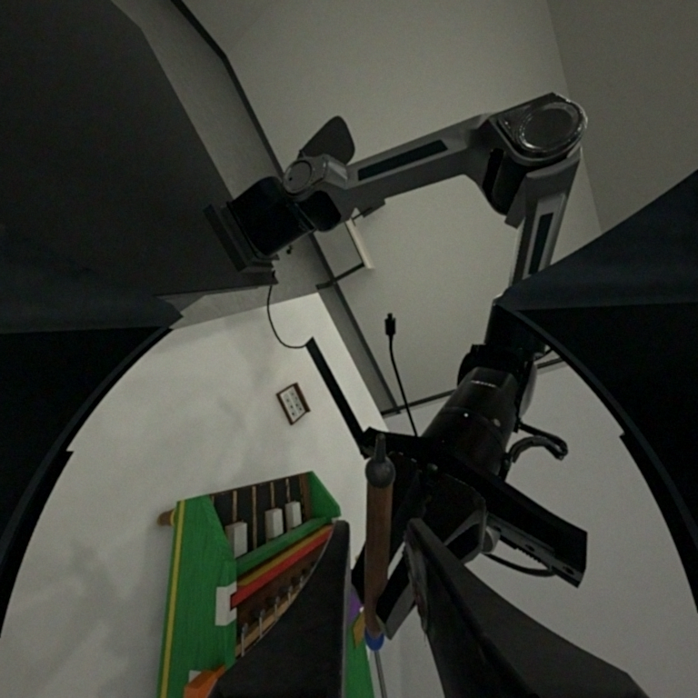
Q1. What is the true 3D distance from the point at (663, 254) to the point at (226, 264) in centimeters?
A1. 43.3

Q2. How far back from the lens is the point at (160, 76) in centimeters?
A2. 39.6

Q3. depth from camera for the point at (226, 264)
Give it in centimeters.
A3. 36.6

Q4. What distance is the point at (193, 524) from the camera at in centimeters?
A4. 20.0

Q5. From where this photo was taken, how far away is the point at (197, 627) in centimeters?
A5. 16.7

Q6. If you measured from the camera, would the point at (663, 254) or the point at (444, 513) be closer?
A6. point at (663, 254)

